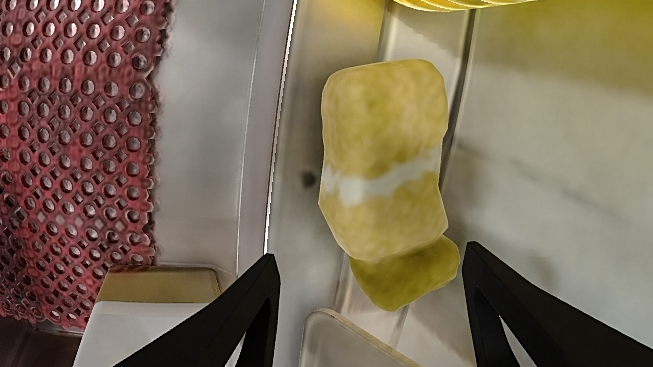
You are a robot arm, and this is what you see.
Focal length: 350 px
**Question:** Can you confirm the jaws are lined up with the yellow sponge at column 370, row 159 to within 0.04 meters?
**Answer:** Yes.

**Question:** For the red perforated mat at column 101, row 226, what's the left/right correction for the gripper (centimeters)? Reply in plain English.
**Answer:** The lateral move that lines the hand up with the red perforated mat at column 101, row 226 is 24.5 centimeters left.

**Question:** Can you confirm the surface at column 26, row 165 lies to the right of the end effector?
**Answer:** No.

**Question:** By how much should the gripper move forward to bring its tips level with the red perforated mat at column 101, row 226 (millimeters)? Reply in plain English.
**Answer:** In the pointing direction, the distance still to close between the jaws and the red perforated mat at column 101, row 226 is 122 millimeters.

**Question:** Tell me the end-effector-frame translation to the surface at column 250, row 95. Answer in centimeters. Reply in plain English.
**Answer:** In the end effector's own frame, reaching the surface at column 250, row 95 takes a move of 9.8 centimeters left, 1.4 centimeters down and 20.8 centimeters forward.

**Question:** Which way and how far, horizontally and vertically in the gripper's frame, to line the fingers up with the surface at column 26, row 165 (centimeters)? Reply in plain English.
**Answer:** The sideways and vertical offset from the gripper's axis to the surface at column 26, row 165 is 31.0 centimeters left and 3.4 centimeters down.

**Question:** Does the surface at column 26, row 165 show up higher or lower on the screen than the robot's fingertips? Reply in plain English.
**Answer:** In the picture, the surface at column 26, row 165 appears higher than the robot's fingertips.

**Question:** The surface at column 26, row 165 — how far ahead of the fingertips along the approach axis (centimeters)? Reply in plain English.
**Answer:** In the gripper's forward direction, the gap from the tips to the surface at column 26, row 165 measures 11.1 centimeters.

